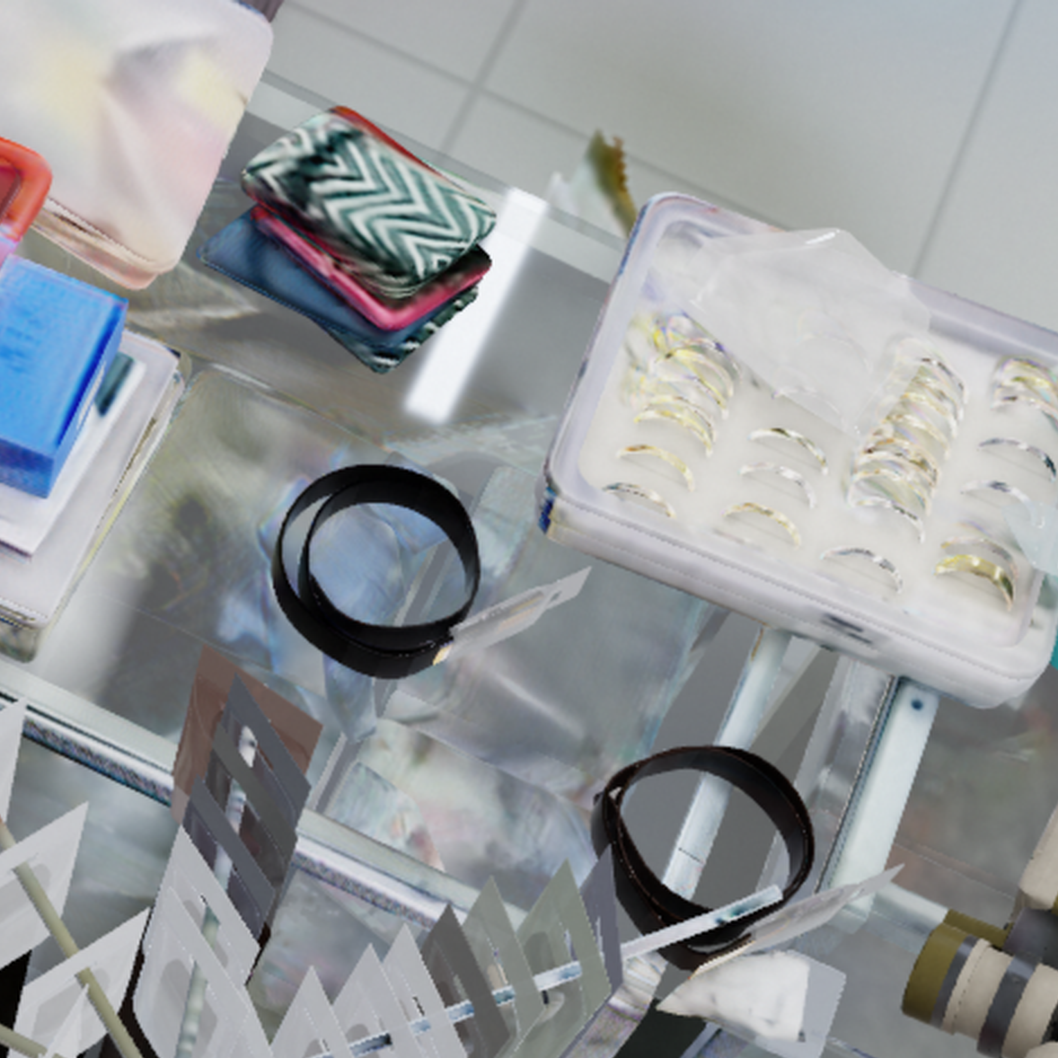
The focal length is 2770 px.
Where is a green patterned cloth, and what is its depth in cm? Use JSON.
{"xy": [425, 224], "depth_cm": 210.7}
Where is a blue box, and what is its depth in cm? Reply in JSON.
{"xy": [41, 384], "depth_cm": 187.9}
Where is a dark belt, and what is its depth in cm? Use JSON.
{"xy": [765, 930], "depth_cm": 193.6}
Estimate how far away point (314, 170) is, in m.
2.11
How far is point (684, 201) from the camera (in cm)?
217.9
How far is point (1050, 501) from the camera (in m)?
2.15
